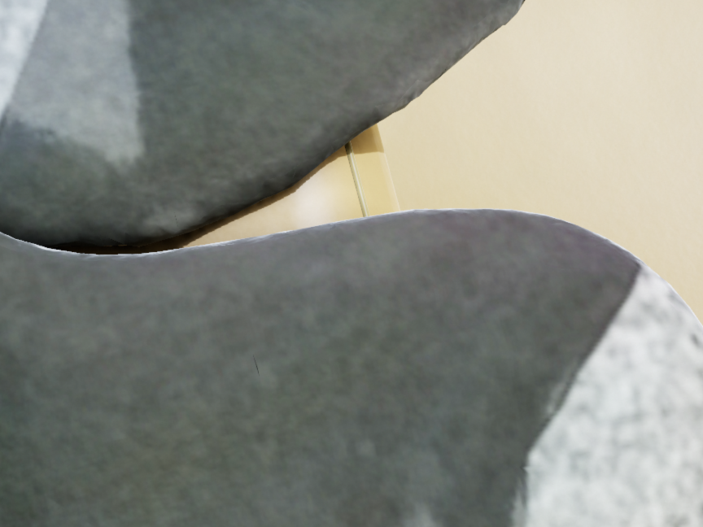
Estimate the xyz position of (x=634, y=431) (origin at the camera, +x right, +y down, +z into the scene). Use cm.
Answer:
(3.8, 2.3, 35.3)

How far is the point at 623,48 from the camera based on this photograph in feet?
2.230

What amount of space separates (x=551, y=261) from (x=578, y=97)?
0.317 meters

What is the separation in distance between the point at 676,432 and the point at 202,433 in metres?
0.064

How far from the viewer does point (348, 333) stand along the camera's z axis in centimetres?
35.5

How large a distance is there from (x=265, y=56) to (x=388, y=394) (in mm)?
58

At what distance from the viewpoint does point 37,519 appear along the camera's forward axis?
0.349 meters

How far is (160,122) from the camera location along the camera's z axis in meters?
0.376

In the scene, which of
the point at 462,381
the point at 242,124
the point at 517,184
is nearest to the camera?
the point at 462,381

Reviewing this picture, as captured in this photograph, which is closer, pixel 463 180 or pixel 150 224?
pixel 150 224

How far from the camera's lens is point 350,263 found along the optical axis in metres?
0.360

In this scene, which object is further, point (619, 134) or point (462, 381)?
point (619, 134)

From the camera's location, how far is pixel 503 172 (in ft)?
2.197

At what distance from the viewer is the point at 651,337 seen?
35.9cm

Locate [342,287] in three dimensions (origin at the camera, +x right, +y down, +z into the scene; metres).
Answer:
(-0.001, 0.003, 0.357)

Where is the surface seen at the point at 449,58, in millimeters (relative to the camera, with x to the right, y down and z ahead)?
(15, -31, 394)

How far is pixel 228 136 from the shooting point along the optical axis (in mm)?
377

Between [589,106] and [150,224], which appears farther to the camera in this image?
[589,106]

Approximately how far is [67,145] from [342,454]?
62mm

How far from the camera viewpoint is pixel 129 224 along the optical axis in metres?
0.374

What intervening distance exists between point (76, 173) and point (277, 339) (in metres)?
0.042

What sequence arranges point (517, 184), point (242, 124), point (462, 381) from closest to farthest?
point (462, 381), point (242, 124), point (517, 184)
